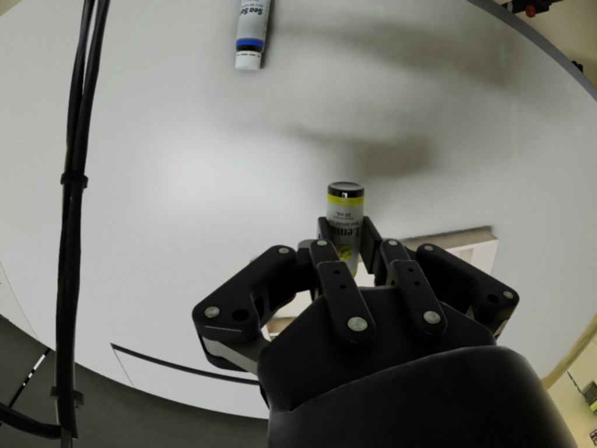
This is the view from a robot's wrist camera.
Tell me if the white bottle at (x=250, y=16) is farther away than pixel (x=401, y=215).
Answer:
No
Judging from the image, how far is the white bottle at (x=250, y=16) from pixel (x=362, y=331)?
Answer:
About 21.9 cm
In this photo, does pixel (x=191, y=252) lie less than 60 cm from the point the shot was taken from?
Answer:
Yes
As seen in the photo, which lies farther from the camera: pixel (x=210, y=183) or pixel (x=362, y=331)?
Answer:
Pixel (x=210, y=183)
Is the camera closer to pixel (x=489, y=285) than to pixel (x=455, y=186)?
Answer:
Yes
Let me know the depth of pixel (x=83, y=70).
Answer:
About 6.7 cm
